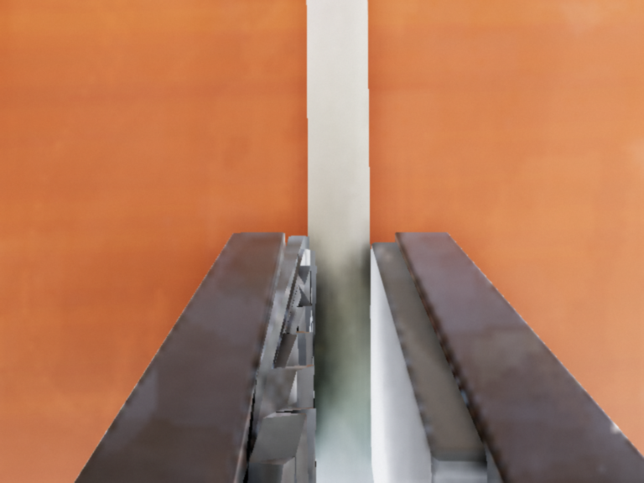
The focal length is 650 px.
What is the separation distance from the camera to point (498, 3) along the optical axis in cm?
11.8

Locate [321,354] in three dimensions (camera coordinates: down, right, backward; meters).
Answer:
(0.014, 0.000, -0.081)

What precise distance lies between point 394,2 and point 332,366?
0.070 metres

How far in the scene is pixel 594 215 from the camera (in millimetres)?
116

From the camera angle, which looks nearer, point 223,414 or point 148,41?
point 223,414

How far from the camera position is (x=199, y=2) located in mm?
117

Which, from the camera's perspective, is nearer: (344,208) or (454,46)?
(344,208)

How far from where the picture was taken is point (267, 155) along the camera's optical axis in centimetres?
11.5

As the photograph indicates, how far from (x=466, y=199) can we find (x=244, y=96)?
1.70 inches

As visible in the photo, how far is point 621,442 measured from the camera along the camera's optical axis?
0.116ft

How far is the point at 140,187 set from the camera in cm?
11.5

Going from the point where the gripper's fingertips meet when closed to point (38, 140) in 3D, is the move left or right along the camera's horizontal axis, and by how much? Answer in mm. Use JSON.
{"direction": "left", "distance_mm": 52}

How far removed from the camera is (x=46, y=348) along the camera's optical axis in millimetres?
113

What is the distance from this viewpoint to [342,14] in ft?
0.266

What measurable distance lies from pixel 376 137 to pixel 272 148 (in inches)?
0.73

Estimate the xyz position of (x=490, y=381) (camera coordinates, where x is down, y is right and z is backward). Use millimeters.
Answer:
(9, 11, -42)

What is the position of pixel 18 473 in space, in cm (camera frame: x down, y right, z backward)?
(3.9, -5.2, -11.1)

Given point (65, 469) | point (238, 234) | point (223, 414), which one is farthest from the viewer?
point (65, 469)

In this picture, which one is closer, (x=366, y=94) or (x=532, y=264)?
(x=366, y=94)

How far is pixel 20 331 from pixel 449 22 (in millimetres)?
93

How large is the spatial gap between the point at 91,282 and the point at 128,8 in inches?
1.93

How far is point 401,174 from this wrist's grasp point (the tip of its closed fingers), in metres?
0.043

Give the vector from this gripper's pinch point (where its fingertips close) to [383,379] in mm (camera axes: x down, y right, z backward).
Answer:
(1, 4, 19)

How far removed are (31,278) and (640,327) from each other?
0.106 m

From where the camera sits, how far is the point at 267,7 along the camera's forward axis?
0.384 ft

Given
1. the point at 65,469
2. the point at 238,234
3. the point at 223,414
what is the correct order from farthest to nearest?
the point at 65,469 → the point at 238,234 → the point at 223,414

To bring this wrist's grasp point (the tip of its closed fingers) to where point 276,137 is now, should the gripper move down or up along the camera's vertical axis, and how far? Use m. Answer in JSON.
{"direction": "up", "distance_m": 0.031}
